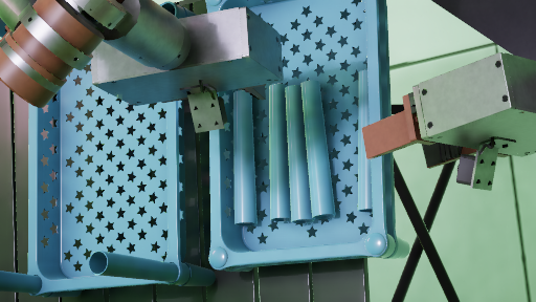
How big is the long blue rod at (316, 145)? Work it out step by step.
True span ≈ 13.1 cm
Edge pixels: (310, 80), (324, 219)
Span in pixels = √((324 - 310)² + (219 - 80)²) = 140 px
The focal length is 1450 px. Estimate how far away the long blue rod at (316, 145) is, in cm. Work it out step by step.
Depth = focal length · true span / span in pixels = 1450 · 13.1 / 140 = 135.7 cm
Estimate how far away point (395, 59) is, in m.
1.917
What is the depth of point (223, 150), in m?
1.394
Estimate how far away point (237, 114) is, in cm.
140.5
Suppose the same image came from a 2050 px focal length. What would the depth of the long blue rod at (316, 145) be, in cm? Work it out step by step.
Depth = focal length · true span / span in pixels = 2050 · 13.1 / 140 = 191.8 cm
